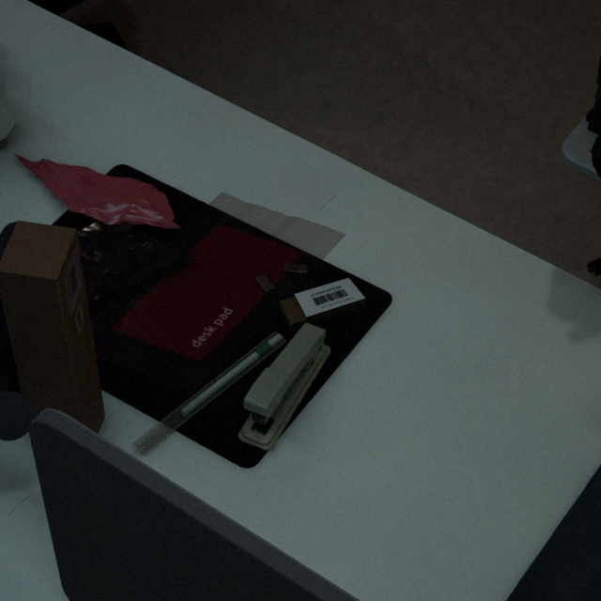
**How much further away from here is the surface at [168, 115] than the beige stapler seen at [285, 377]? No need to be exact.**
0.4 m.

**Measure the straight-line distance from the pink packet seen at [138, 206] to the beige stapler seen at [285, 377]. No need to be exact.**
0.3 m.

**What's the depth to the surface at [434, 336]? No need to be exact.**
1.7 m.

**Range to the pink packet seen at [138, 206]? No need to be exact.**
1.8 m.

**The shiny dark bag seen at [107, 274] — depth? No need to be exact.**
1.8 m.

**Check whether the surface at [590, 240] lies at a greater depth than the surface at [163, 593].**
Yes.

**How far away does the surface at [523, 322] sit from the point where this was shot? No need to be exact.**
1.7 m.

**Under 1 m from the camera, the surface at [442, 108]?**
No.

